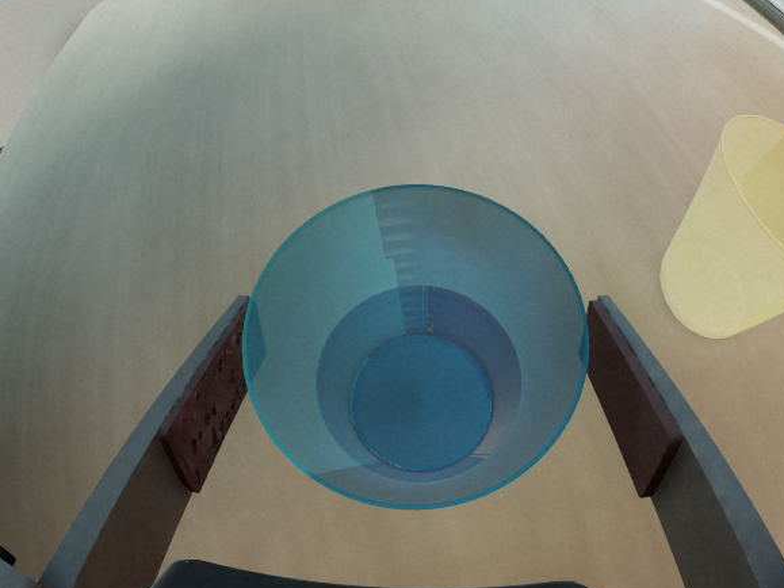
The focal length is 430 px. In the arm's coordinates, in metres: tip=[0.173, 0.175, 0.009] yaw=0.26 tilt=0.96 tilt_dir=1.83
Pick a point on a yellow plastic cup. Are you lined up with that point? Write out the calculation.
Yellow plastic cup: at (729, 241)
Where the gripper would land if lowered vertically: (423, 350)
Offset right in the picture ≈ 0.106 m
Offset up in the picture ≈ 0.026 m
Picture right, in the arm's axes = (cos(yaw), sin(yaw)) = (cos(0.26), sin(0.26)) = (0.966, 0.257)
Picture up, in the arm's axes = (-sin(yaw), cos(yaw)) = (-0.257, 0.966)
Move = offset right * picture right + offset up * picture up = 0.106 * (0.966, 0.257) + 0.026 * (-0.257, 0.966) = (0.096, 0.052) m
Target = tip + move = (0.173, 0.175) + (0.096, 0.052) = (0.269, 0.227) m
Distance to move = sqrt(0.096^2 + 0.052^2) = 0.109 m
Lined up (within 0.02 m)? 0.109 >= 0.02, so no
